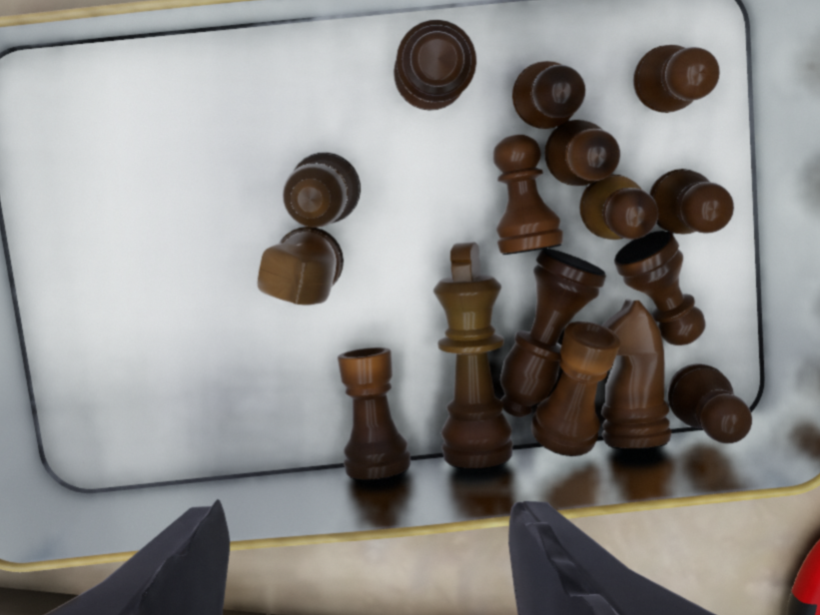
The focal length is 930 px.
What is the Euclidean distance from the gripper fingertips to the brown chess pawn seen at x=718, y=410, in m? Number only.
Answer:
0.105
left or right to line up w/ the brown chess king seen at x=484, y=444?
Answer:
right
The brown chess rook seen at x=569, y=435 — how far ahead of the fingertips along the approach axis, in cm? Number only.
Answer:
5.6
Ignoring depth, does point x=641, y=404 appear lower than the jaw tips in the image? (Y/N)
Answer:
N
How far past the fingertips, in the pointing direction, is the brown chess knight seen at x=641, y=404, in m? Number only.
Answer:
0.060
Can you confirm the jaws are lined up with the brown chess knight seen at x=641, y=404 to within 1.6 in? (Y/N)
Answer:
N
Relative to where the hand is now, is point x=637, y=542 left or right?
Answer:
right
